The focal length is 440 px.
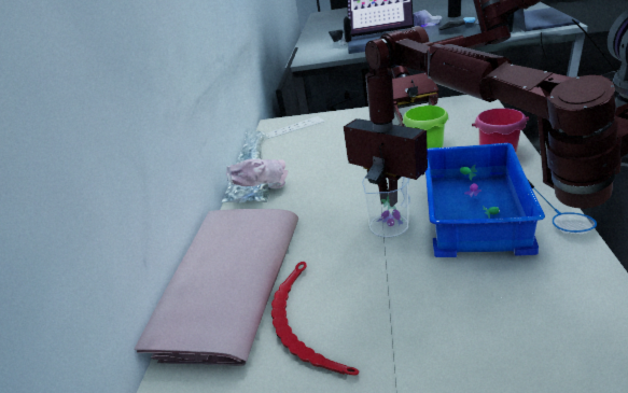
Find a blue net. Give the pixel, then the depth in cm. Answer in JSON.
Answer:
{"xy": [562, 220], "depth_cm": 85.8}

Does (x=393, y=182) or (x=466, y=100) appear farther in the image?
(x=466, y=100)

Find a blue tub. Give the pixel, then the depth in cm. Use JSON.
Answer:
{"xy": [500, 235], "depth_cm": 79.5}

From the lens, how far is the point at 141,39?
0.823 m

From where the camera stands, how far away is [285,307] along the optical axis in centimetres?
78.7

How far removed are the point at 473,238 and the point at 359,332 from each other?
0.282 m

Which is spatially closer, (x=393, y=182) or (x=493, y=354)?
(x=493, y=354)

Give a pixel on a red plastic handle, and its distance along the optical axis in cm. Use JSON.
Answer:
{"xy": [280, 314], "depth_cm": 76.7}

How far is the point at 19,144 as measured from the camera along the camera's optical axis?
1.706ft

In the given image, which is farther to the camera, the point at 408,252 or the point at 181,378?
the point at 408,252

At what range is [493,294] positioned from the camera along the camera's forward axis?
736 mm

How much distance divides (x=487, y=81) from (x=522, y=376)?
0.412 meters

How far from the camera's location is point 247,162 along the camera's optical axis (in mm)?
1068

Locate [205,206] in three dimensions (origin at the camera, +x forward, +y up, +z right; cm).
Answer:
(103.6, -2.4, -25.8)

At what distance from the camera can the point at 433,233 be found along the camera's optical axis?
899mm

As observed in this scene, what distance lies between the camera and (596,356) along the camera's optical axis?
61.0 centimetres

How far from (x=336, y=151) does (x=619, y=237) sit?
2.471 ft

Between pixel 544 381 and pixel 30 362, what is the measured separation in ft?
2.148

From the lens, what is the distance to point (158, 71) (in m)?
0.877

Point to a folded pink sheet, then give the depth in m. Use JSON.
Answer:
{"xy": [232, 240], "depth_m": 0.913}

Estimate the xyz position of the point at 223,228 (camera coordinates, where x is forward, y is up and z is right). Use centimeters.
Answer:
(95.4, -7.1, -19.8)
